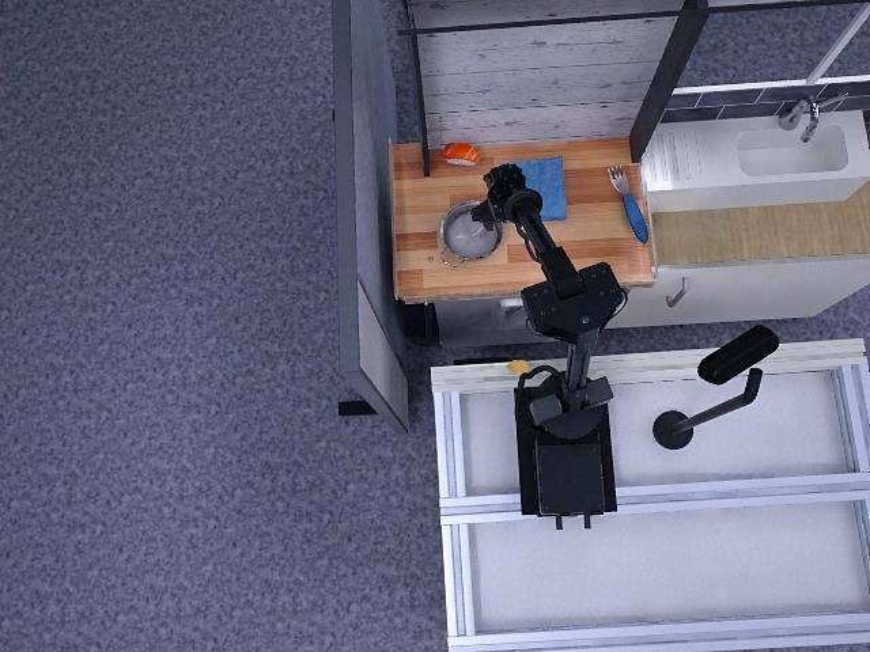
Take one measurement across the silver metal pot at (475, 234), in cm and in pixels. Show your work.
True size ≈ 10.0 cm
Opposite edges: (440, 234), (502, 234)
Size in the image = 502 - 440 = 62 px
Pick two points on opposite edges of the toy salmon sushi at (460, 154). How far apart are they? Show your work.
True size ≈ 6.1 cm
Opposite edges: (443, 154), (480, 154)
Size in the image = 480 - 443 = 37 px
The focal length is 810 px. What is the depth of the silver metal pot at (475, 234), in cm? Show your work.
Distance from the camera = focal length × true size / size in the image = 810 × 10.0 / 62 = 130.6 cm
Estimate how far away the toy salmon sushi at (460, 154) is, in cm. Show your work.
Distance from the camera = focal length × true size / size in the image = 810 × 6.1 / 37 = 133.5 cm
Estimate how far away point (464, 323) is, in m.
1.56
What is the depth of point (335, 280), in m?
1.84
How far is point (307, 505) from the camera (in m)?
1.73
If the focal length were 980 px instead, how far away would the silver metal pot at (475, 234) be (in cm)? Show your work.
Distance from the camera = focal length × true size / size in the image = 980 × 10.0 / 62 = 158.1 cm
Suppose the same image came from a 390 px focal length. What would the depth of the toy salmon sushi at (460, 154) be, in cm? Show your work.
Distance from the camera = focal length × true size / size in the image = 390 × 6.1 / 37 = 64.3 cm
